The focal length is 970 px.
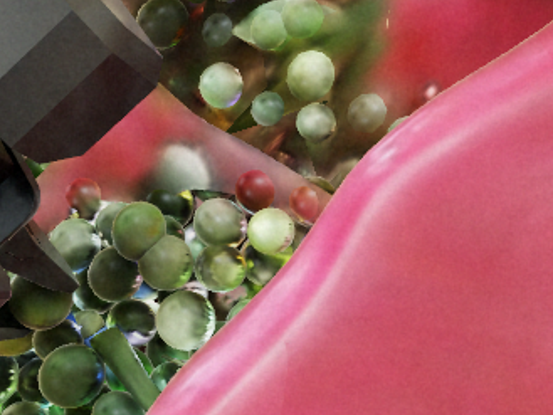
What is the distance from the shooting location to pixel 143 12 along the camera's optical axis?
0.391 m

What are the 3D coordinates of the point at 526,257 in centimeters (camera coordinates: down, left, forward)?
(1.1, -5.7, 21.9)

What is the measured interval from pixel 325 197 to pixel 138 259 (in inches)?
2.77

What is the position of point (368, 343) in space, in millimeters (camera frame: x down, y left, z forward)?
(29, -20, 205)

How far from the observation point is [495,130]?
21.3cm

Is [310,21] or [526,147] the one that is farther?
[310,21]

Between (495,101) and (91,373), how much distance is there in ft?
0.615

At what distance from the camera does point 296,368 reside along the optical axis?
0.199 meters

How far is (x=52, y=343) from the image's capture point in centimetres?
35.1

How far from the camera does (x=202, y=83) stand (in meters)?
0.383

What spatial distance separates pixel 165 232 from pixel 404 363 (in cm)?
15.9

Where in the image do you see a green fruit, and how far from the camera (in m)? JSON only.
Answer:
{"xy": [142, 219], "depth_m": 0.343}

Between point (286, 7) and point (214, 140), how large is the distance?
0.059 metres

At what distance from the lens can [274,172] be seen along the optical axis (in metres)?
0.357

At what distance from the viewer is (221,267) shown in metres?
0.349

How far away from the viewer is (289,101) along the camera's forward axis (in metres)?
0.373
